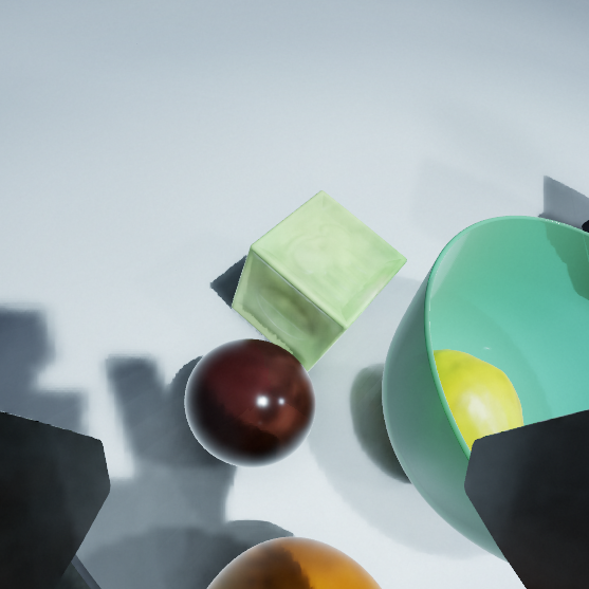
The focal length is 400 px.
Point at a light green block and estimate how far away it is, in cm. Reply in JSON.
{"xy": [305, 315], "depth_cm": 17.9}
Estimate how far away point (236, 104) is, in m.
0.289
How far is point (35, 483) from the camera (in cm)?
5.4
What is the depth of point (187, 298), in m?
0.210
